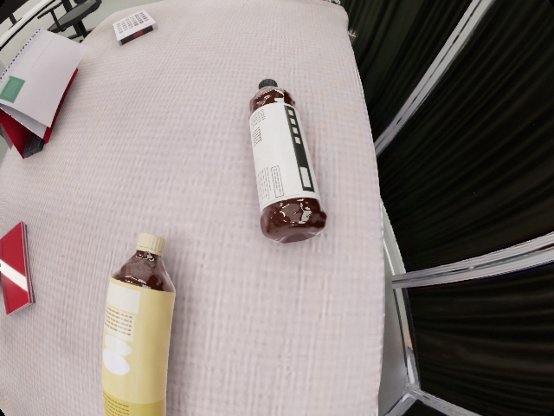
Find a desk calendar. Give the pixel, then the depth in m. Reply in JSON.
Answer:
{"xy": [55, 69], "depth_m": 0.236}

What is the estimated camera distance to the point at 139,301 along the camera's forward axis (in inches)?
5.91

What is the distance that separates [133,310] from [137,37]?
0.548 metres

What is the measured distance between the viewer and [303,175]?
0.201 metres

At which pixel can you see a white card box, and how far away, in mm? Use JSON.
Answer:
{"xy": [126, 28], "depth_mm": 360}

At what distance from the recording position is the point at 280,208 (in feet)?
0.619

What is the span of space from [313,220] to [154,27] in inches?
21.53

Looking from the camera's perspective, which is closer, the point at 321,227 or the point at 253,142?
the point at 321,227

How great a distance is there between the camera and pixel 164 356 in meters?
0.157

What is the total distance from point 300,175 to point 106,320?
0.681 feet

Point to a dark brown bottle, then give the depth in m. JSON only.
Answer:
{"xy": [281, 158], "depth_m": 0.204}

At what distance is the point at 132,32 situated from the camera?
349 millimetres

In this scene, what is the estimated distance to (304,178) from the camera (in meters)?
0.201

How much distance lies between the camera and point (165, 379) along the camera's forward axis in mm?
154

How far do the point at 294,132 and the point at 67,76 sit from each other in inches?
17.54

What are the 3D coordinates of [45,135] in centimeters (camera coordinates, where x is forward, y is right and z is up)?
(25.1, -39.8, 12.4)

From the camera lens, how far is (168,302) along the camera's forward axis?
171mm

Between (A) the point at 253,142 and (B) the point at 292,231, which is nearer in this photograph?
(B) the point at 292,231

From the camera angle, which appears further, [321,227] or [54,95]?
[54,95]

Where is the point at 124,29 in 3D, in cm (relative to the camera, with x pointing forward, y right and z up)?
(35.7, -35.8, 41.7)
